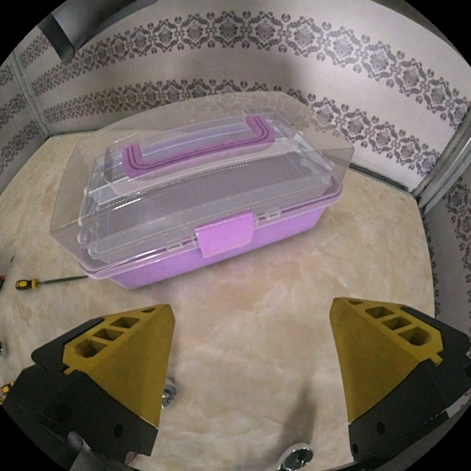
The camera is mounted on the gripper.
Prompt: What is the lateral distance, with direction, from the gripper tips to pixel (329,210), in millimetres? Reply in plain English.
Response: About 117 millimetres to the right.

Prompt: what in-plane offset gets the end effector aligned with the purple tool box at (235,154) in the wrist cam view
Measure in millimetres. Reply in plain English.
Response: Shift 11 millimetres to the left and 72 millimetres up.

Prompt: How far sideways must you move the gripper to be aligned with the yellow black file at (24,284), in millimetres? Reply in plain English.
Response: 337 millimetres to the left, more or less.

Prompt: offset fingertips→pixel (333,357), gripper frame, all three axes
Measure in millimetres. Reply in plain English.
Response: 94 millimetres to the right, 111 millimetres down and 34 millimetres forward from the fingertips.

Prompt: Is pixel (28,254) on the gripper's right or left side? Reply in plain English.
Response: Easy: left.

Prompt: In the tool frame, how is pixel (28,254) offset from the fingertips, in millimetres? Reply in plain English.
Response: Using the gripper's own axes, the move from the fingertips to pixel (28,254) is 382 millimetres to the left, 44 millimetres down and 98 millimetres forward.

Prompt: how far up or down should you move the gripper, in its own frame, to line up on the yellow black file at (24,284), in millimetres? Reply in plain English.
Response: Roughly 68 millimetres down.

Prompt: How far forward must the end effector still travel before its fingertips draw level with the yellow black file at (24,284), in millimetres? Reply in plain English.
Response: Around 45 millimetres forward.

